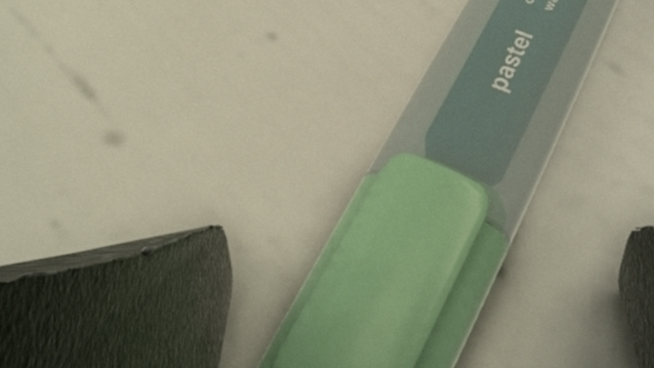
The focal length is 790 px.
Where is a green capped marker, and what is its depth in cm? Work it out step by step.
Pixel: (551, 34)
Edge pixels: (466, 1), (590, 66)
Size in the image = sqrt((590 - 466)^2 + (66 - 1)^2) = 140 px
Real size ≈ 2.4 cm
Depth = focal length * real size / size in the image = 790 * 2.4 / 140 = 13.5 cm
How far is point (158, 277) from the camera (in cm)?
8.5
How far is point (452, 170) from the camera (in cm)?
11.7
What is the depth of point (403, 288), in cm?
10.7
